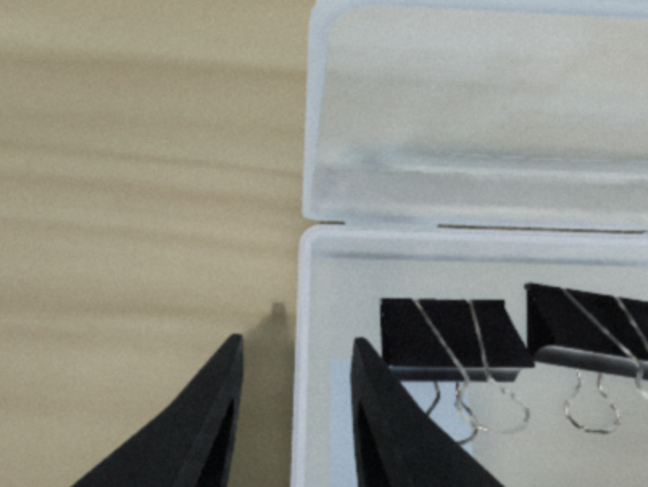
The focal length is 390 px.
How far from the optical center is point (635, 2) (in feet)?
0.12

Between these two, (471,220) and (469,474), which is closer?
(469,474)

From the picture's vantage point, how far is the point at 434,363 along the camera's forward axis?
0.14 metres

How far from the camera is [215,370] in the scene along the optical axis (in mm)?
86

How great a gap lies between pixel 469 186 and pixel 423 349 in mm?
59

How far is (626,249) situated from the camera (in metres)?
0.15

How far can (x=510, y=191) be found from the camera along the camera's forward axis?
132mm

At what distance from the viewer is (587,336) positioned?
15.1 centimetres

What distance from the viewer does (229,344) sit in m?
0.10

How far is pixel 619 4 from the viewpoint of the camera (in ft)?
0.12

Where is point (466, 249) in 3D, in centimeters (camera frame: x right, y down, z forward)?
(5.7, 0.0, 16.0)

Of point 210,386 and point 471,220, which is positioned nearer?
point 210,386

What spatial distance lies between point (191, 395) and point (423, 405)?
0.357ft

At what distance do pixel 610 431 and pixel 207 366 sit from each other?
157mm

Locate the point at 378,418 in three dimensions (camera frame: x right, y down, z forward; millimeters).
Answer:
(10, 32, 80)

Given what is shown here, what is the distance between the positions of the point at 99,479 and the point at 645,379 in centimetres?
18.7

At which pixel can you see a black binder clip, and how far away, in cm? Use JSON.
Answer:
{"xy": [410, 347], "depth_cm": 14.7}
